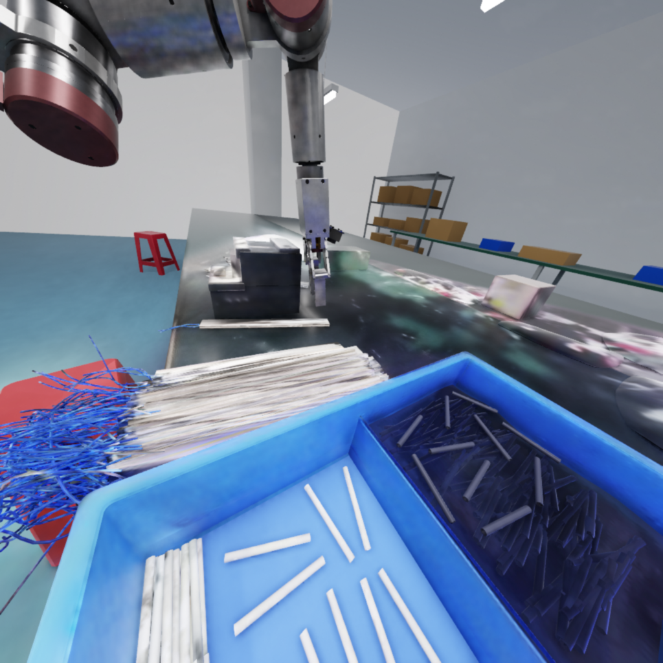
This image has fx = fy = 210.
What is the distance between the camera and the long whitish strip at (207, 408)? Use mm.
about 210mm
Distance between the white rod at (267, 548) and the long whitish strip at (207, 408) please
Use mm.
about 124mm
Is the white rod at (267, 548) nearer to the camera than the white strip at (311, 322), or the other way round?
the white rod
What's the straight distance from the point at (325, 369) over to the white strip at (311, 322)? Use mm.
about 216mm
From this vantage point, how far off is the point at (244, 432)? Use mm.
about 200mm
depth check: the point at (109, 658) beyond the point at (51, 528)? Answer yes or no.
no
